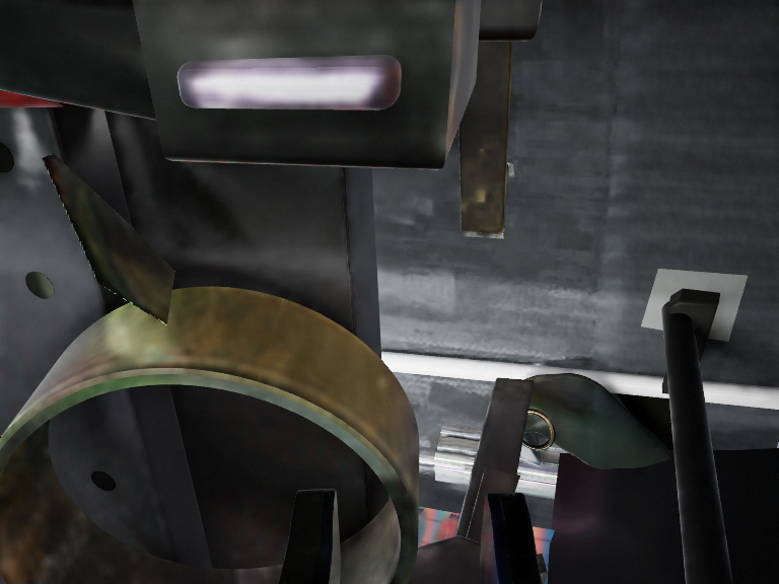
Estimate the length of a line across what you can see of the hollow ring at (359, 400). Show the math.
True size ~ 5.9 cm
Opposite edges: (51, 368), (389, 368)
Size in the image = 389 - 51 = 338 px
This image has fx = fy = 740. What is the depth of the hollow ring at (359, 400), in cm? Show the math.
Depth = focal length * true size / size in the image = 740 * 5.9 / 338 = 12.9 cm
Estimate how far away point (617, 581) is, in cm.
97.4
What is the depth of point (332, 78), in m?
0.067
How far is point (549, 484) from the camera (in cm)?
117.7
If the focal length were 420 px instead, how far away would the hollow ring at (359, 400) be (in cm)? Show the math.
Depth = focal length * true size / size in the image = 420 * 5.9 / 338 = 7.3 cm
